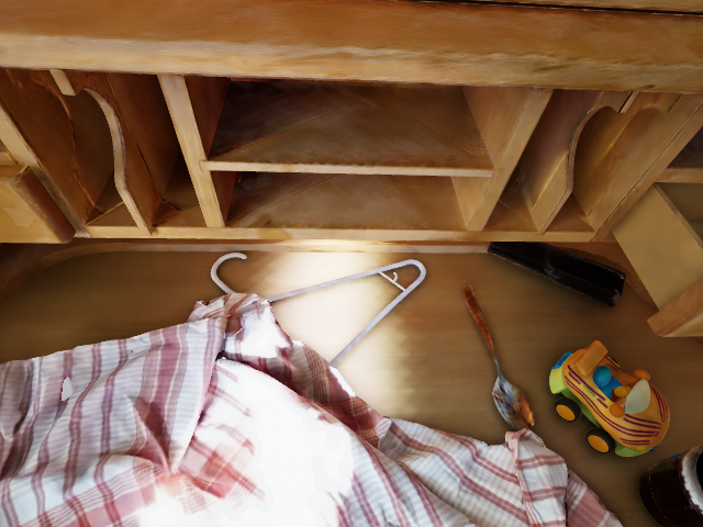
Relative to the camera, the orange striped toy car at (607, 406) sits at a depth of 41.7 centimeters.
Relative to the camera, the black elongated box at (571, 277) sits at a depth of 55.2 centimeters.
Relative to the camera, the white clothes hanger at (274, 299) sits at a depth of 52.4 centimeters.
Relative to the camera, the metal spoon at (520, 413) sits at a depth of 44.9 centimeters.
